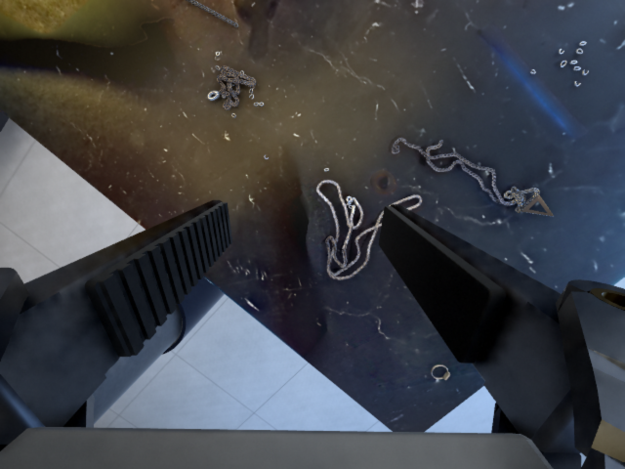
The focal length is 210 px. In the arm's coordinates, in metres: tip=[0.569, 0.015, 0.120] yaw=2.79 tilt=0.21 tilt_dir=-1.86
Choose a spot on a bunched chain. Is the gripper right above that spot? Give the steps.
Bunched chain: at (234, 93)
Going straight down, the gripper lands at: (310, 207)
Offset right in the image ≈ -0.067 m
Offset up in the image ≈ 0.097 m
Image right, in the arm's axes = (cos(yaw), sin(yaw)) = (cos(2.79), sin(2.79)) = (-0.939, 0.344)
Image up, in the arm's axes = (-sin(yaw), cos(yaw)) = (-0.344, -0.939)
Move = offset right · image right + offset up · image up = -0.067 · (-0.939, 0.344) + 0.097 · (-0.344, -0.939) = (0.030, -0.114) m
Goal = tip + move = (0.569, 0.015) + (0.030, -0.114) = (0.599, -0.099) m
Length of the move = √(0.030² + (-0.114)²) = 0.118 m
Lined up (within 0.02 m)? 0.118 ≥ 0.02, so no
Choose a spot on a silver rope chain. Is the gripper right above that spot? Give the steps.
Silver rope chain: at (331, 254)
Going straight down, the gripper lands at: (310, 207)
Offset right in the image ≈ 0.022 m
Offset up in the image ≈ -0.044 m
Image right, in the arm's axes = (cos(yaw), sin(yaw)) = (cos(2.79), sin(2.79)) = (-0.939, 0.344)
Image up, in the arm's axes = (-sin(yaw), cos(yaw)) = (-0.344, -0.939)
Move = offset right · image right + offset up · image up = 0.022 · (-0.939, 0.344) + (-0.044) · (-0.344, -0.939) = (-0.006, 0.049) m
Goal = tip + move = (0.569, 0.015) + (-0.006, 0.049) = (0.563, 0.064) m
Length of the move = √((-0.006)² + 0.049²) = 0.049 m
Lined up (within 0.02 m)? 0.049 ≥ 0.02, so no
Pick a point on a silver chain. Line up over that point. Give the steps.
Silver chain: at (519, 194)
Going straight down, the gripper lands at: (310, 207)
Offset right in the image ≈ 0.187 m
Offset up in the image ≈ 0.015 m
Image right, in the arm's axes = (cos(yaw), sin(yaw)) = (cos(2.79), sin(2.79)) = (-0.939, 0.344)
Image up, in the arm's axes = (-sin(yaw), cos(yaw)) = (-0.344, -0.939)
Move = offset right · image right + offset up · image up = 0.187 · (-0.939, 0.344) + 0.015 · (-0.344, -0.939) = (-0.181, 0.050) m
Goal = tip + move = (0.569, 0.015) + (-0.181, 0.050) = (0.388, 0.065) m
Length of the move = √((-0.181)² + 0.050²) = 0.188 m
Already lined up (within 0.02 m)? 0.188 ≥ 0.02, so no
